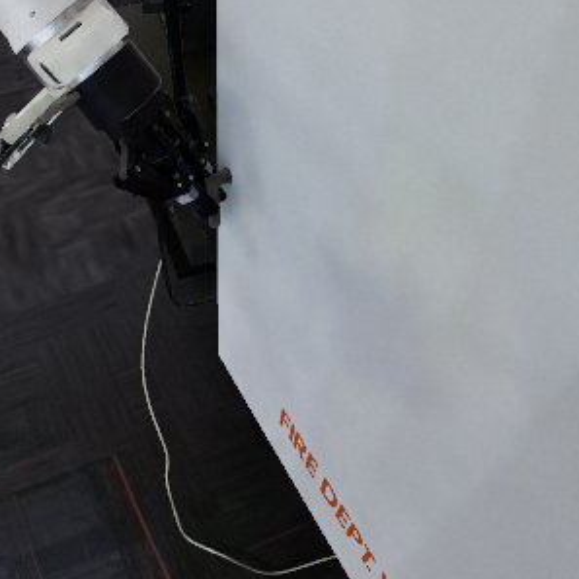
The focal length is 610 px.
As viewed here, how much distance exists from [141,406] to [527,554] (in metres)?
1.54

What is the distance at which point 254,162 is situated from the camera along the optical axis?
0.49 metres

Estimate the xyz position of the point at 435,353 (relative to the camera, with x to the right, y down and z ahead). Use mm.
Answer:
(87, 37, 354)

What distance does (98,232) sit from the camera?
7.126 feet

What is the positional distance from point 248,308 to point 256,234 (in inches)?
4.53

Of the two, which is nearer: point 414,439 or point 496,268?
point 496,268

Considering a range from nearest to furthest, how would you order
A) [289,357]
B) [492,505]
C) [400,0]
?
[400,0] → [492,505] → [289,357]

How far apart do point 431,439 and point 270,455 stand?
134.8 cm

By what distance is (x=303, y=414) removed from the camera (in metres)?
0.59

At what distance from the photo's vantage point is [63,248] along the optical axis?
2109 millimetres

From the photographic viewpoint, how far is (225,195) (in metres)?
0.57

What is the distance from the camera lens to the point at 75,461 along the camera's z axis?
1595mm

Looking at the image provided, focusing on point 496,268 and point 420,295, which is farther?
point 420,295

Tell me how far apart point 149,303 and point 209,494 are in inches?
27.53

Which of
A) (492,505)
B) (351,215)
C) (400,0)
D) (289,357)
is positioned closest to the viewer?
(400,0)

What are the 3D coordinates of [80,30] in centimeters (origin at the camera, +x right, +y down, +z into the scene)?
(-14.8, -19.4, 40.3)

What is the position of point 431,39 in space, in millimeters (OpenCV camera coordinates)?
(68, -116, 264)

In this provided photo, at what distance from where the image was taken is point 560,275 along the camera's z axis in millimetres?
247

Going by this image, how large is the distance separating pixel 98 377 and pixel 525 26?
1746mm

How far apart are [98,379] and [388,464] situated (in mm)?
1481

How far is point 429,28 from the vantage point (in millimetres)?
262

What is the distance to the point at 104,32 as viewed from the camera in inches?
15.64

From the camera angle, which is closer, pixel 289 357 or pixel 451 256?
pixel 451 256
